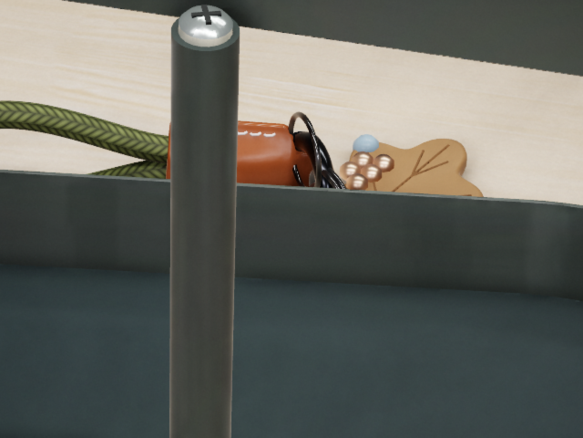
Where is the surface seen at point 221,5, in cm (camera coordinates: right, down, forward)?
(-1.2, -3.8, 50.1)

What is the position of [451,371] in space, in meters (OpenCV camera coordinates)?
(0.039, 0.037, 0.690)

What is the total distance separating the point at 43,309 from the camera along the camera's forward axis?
70.7 cm

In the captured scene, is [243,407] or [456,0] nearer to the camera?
[456,0]

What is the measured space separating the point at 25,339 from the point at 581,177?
15.9cm

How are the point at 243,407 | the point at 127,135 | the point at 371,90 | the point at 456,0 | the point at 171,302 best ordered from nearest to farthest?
the point at 456,0 < the point at 171,302 < the point at 243,407 < the point at 127,135 < the point at 371,90

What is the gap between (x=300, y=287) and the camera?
71.5cm

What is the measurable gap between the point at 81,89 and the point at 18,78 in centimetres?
1.9

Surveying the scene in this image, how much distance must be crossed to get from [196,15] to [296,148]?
0.24 meters

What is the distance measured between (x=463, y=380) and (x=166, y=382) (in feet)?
0.24

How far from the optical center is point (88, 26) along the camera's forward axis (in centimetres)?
80.6

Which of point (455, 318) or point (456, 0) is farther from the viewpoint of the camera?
point (455, 318)

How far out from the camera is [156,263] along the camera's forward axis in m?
0.72

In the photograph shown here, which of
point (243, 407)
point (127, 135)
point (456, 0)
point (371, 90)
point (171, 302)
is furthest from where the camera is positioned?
point (371, 90)

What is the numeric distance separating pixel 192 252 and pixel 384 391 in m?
0.17

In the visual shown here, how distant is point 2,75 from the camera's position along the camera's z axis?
78.7 cm

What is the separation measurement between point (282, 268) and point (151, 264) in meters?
0.03

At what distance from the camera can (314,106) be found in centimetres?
77.7

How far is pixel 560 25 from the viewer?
1.617 ft

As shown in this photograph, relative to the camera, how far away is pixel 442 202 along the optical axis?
0.70 m

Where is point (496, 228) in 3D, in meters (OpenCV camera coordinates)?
(0.051, 0.002, 0.702)

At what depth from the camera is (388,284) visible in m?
0.71

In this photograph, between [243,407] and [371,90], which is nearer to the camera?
[243,407]
